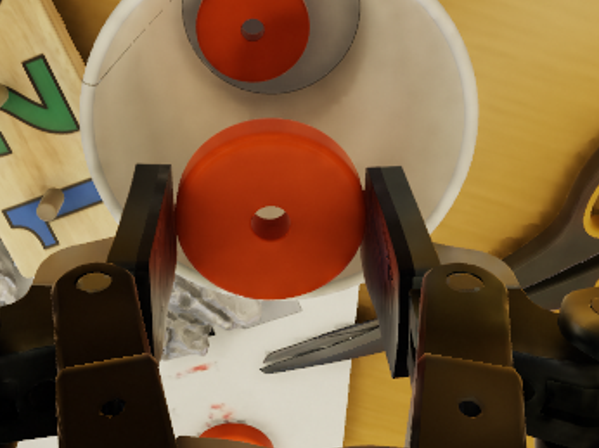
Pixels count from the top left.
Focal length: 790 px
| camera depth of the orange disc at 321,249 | 15.5 cm |
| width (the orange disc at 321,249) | 3.7 cm |
